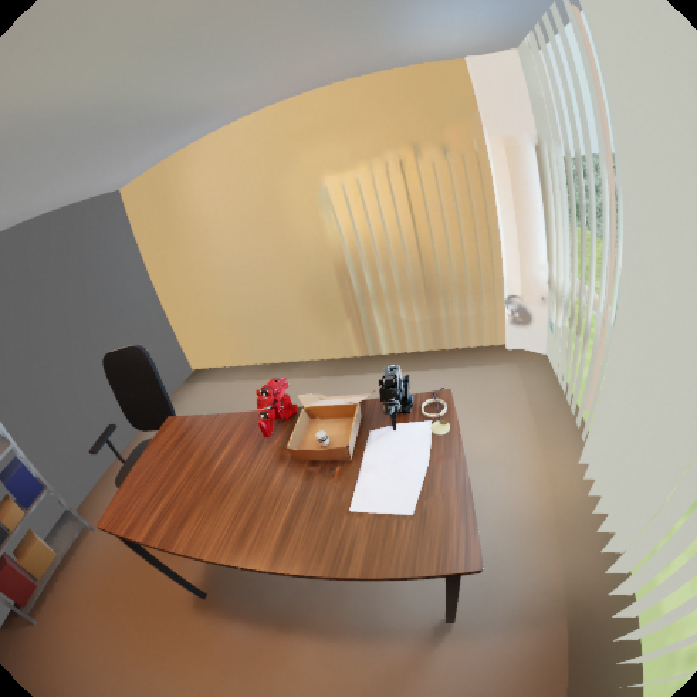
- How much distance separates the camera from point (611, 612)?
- 71.0 centimetres
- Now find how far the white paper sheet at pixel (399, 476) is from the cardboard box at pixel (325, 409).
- 40.9 centimetres
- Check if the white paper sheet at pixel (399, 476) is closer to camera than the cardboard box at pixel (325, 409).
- yes
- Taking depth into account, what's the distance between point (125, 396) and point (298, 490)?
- 144.8 centimetres
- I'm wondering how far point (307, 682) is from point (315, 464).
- 103.4 centimetres
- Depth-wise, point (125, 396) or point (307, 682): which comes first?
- point (307, 682)
